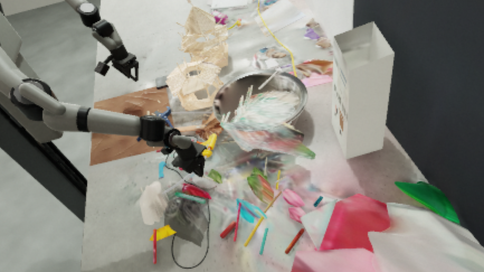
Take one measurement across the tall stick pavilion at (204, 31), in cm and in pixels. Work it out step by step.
Actual span ≈ 18.2 cm
Opposite edges: (185, 31), (226, 31)
Span in the image = 226 - 185 = 41 px
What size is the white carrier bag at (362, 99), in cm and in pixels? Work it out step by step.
Actual span ≈ 38.1 cm
Opposite edges: (361, 154), (364, 24)
Span in the image = √((364 - 361)² + (154 - 24)²) = 130 px
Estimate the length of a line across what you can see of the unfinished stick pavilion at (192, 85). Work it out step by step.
Actual span ≈ 20.9 cm
Opposite edges: (180, 101), (212, 62)
Span in the image = √((212 - 180)² + (101 - 62)²) = 50 px
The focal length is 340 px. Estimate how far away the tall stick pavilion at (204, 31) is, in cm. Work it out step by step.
Distance from the camera = focal length × actual span / span in the image = 340 × 18.2 / 41 = 150.9 cm
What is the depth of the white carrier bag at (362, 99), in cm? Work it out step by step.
Distance from the camera = focal length × actual span / span in the image = 340 × 38.1 / 130 = 99.6 cm
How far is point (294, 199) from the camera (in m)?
1.023
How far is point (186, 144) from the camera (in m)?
0.975
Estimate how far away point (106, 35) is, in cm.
121.3
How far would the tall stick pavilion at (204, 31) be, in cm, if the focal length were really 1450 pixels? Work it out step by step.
Distance from the camera = focal length × actual span / span in the image = 1450 × 18.2 / 41 = 643.7 cm
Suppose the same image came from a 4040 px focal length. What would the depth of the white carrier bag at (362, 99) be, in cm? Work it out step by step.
Distance from the camera = focal length × actual span / span in the image = 4040 × 38.1 / 130 = 1184.0 cm
